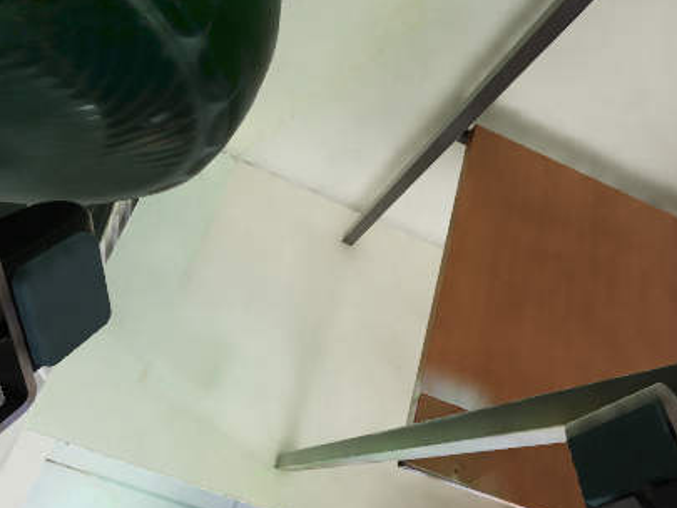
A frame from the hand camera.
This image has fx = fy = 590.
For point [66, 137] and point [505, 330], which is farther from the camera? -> point [505, 330]
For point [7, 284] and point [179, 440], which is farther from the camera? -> point [179, 440]
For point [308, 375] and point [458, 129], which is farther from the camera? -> point [308, 375]
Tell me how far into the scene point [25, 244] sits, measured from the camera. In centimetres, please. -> 10.3
